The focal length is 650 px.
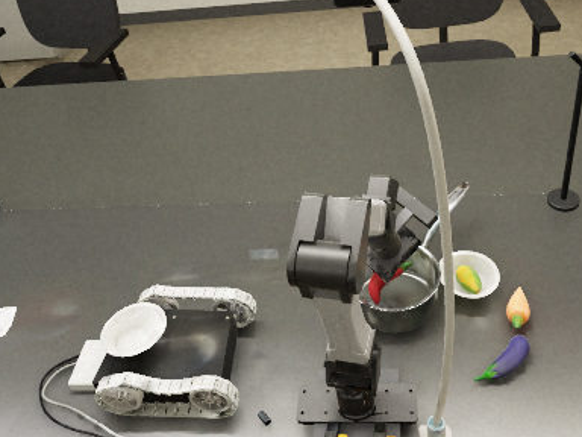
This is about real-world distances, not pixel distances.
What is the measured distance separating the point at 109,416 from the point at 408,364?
0.545 m

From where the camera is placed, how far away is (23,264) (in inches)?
60.88

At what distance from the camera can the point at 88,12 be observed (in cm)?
264.9

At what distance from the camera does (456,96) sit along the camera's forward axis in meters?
1.791

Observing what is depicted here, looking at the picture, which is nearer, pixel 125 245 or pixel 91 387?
pixel 91 387

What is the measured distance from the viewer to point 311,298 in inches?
33.73

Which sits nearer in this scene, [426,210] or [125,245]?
[426,210]

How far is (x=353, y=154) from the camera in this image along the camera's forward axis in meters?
1.667

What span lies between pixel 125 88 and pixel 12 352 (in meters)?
1.003

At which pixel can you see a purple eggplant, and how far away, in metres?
[517,345], 1.142 metres

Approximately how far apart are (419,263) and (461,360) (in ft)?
0.707

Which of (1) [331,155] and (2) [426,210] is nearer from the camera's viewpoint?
(2) [426,210]

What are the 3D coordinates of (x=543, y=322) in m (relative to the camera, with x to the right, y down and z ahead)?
(0.473, 0.194, 1.209)

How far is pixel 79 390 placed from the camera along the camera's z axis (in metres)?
1.264

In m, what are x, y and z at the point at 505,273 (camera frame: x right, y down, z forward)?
(0.435, 0.111, 1.306)

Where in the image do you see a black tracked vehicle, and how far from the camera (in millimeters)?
[161,378], 1174 millimeters

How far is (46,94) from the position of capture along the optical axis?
7.004 ft

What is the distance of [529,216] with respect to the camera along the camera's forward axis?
1.412 metres

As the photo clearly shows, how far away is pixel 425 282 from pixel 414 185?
1.012 ft
